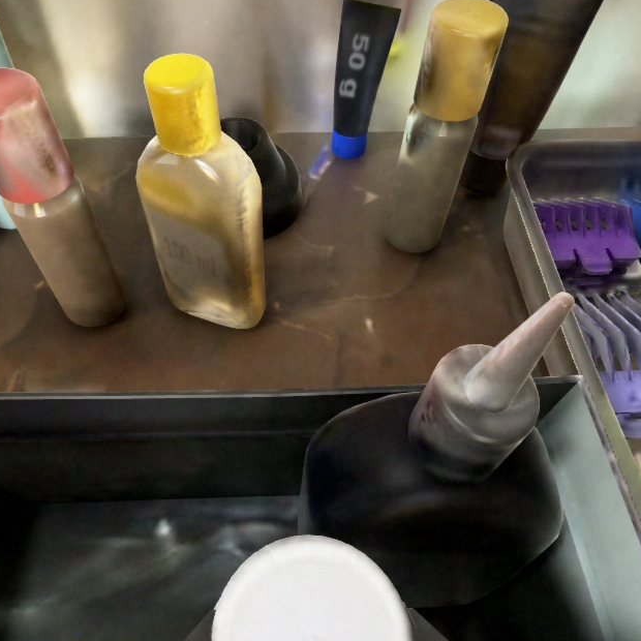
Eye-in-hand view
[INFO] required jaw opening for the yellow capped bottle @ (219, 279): 5 centimetres.
